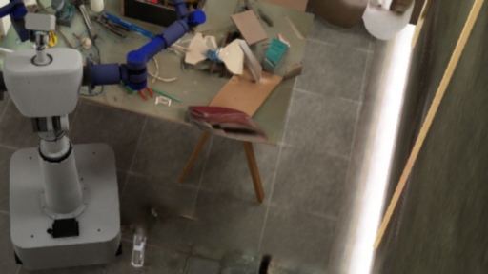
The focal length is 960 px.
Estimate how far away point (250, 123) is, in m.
4.472
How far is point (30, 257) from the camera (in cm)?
486.0
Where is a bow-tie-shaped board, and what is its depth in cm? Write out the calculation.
Position in the image: (196, 48)
Edges: (190, 50), (242, 58)
Size in the image = √((242 − 190)² + (58 − 50)²) = 53 px
Real size ≈ 25.7 cm
Depth = focal length × real size ÷ size in the image = 960 × 25.7 ÷ 53 = 465.5 cm
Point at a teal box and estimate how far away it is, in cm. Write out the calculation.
Position in the image: (274, 63)
Edges: (269, 73), (282, 41)
Size in the image = √((282 − 269)² + (73 − 41)²) = 35 px
Real size ≈ 16.7 cm
Depth = focal length × real size ÷ size in the image = 960 × 16.7 ÷ 35 = 458.1 cm
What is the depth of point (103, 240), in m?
4.823
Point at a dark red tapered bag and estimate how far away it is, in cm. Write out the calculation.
Position in the image: (242, 124)
Edges: (188, 112), (263, 131)
Size in the image = √((263 − 188)² + (131 − 112)²) = 77 px
Real size ≈ 36.2 cm
Depth = focal length × real size ÷ size in the image = 960 × 36.2 ÷ 77 = 451.3 cm
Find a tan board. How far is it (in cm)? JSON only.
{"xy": [244, 27], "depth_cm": 470.6}
